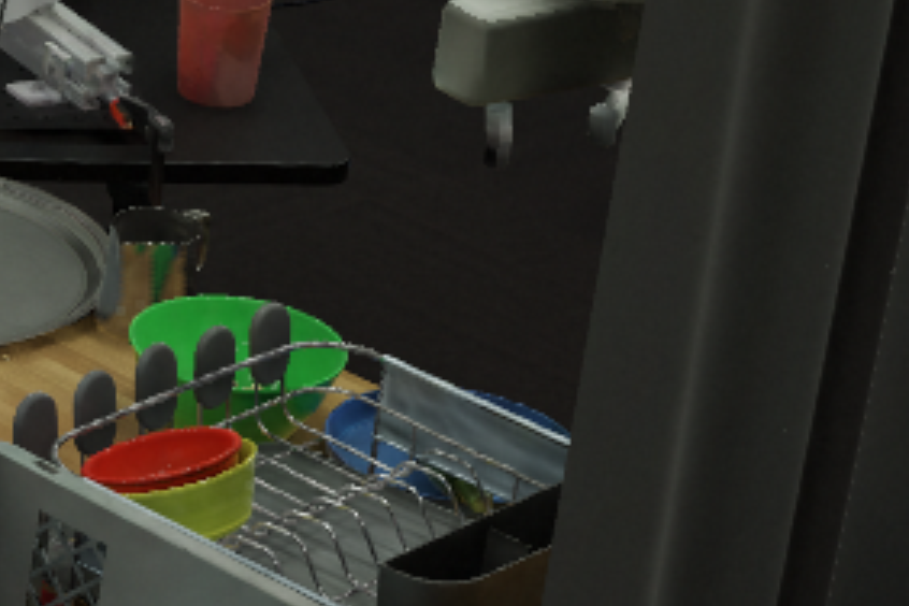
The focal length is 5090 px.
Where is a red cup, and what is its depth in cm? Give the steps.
Location: (230, 27)
Opposite edges: (180, 38), (264, 43)
Span in pixels = √((264 − 180)² + (43 − 38)²) = 84 px
Actual span ≈ 6.9 cm
Depth = focal length × actual span ÷ span in pixels = 5090 × 6.9 ÷ 84 = 418.1 cm
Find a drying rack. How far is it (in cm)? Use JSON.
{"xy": [472, 456], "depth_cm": 352.6}
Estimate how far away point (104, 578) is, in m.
3.331
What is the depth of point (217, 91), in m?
4.223
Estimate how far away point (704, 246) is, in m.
1.716
